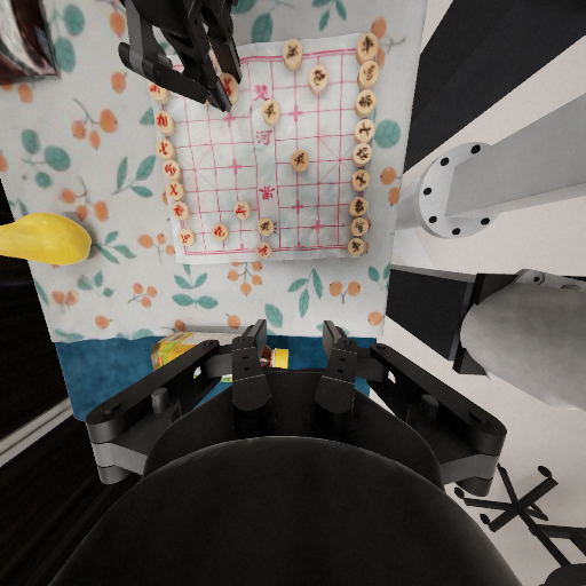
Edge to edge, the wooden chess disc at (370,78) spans 26 millimeters.
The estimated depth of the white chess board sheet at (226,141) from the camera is 244 millimeters.
